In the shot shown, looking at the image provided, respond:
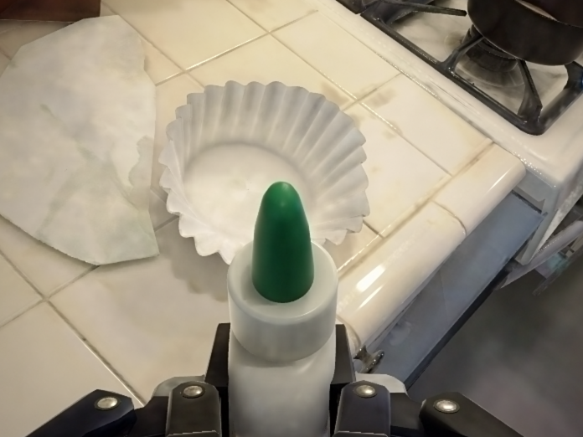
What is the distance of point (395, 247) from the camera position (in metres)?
0.506

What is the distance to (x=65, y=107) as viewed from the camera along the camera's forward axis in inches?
19.18

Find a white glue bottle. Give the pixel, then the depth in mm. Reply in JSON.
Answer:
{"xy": [265, 408], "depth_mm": 154}

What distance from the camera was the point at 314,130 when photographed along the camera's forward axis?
1.683ft

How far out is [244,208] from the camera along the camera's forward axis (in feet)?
1.596

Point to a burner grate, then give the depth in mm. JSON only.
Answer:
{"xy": [531, 114], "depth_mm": 654}

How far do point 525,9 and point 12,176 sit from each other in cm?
49.7

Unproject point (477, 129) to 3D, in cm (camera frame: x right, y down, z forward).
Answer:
(17.9, -8.6, 63.3)

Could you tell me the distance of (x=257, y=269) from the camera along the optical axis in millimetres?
142

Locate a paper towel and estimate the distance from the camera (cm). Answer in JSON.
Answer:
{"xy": [77, 115], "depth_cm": 48.6}

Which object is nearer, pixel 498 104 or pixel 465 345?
pixel 498 104

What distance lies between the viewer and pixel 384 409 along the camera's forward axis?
0.478 feet

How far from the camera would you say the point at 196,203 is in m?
0.477

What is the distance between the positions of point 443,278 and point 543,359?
1.067m

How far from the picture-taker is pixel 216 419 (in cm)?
14.3

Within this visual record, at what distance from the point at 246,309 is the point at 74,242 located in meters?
0.306

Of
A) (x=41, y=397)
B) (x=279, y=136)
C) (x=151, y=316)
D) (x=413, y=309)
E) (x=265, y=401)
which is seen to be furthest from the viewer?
(x=413, y=309)

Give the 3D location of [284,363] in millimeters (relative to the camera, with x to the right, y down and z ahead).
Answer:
(-2, 35, 156)

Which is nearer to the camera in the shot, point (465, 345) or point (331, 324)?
point (331, 324)

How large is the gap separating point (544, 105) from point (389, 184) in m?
0.279
